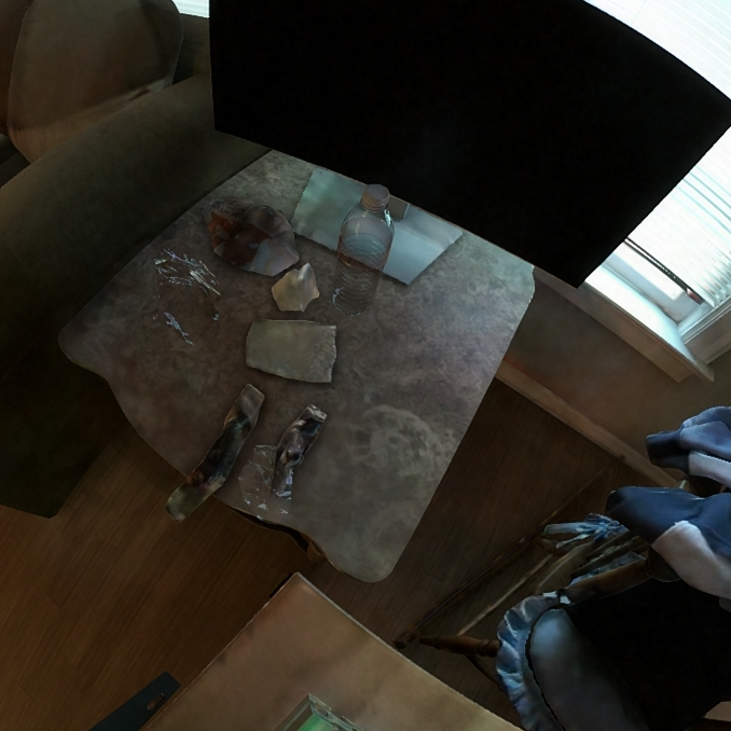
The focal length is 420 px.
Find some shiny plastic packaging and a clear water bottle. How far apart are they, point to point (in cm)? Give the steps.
Shiny plastic packaging: at (266, 495), depth ≈ 41.8 cm
Clear water bottle: at (354, 276), depth ≈ 49.4 cm
Gap in the image plane ≈ 25.9 cm
Depth gap = 49.4 − 41.8 = 7.6 cm
Distance = √(gap in the image plane² + depth gap²) = √(25.9² + 7.6²) = 27.0 cm
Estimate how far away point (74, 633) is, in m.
0.65
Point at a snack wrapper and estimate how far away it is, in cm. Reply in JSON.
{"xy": [235, 231], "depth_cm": 56.6}
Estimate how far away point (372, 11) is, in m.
0.33
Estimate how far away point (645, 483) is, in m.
1.24
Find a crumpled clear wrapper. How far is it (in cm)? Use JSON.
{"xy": [179, 287], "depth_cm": 45.0}
